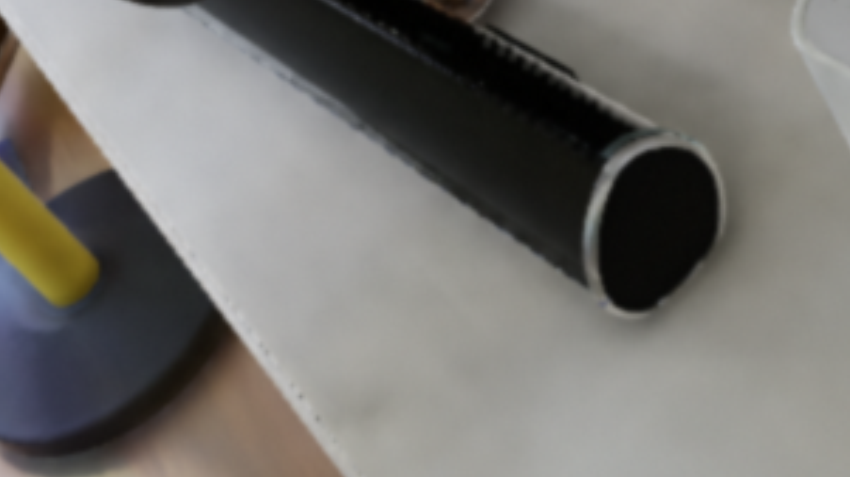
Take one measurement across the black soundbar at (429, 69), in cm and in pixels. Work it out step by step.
Actual size ≈ 7.4 cm
Opposite edges: (378, 143), (465, 20)
Size in the image = √((465 - 378)² + (143 - 20)²) = 151 px
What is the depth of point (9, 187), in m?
1.80
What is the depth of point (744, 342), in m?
0.74
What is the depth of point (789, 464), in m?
0.69
